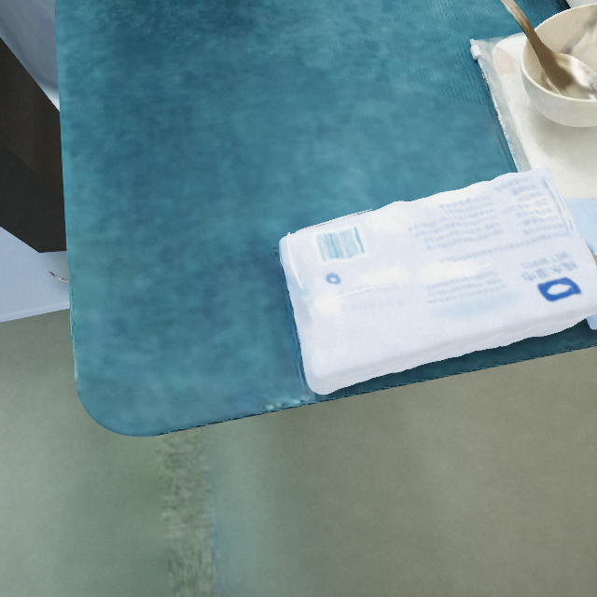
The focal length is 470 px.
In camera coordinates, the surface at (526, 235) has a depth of 0.340 m.
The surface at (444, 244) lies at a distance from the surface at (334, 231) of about 0.081 m.
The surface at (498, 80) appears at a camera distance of 0.469 m.
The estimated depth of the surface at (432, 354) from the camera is 0.343 m.
